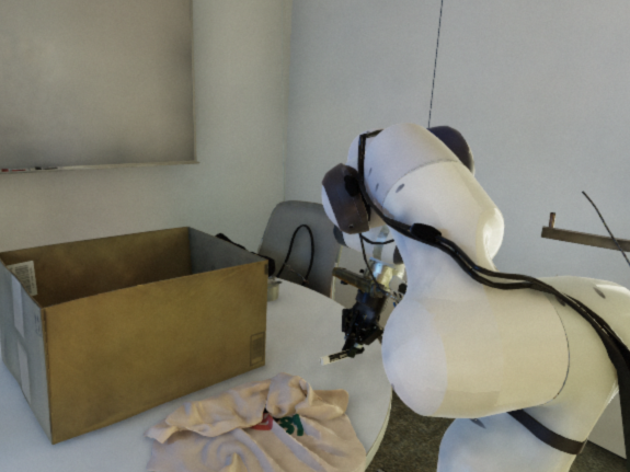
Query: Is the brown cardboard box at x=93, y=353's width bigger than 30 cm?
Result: Yes
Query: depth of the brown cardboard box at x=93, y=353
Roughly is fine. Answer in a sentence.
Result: I'd estimate 87 cm.
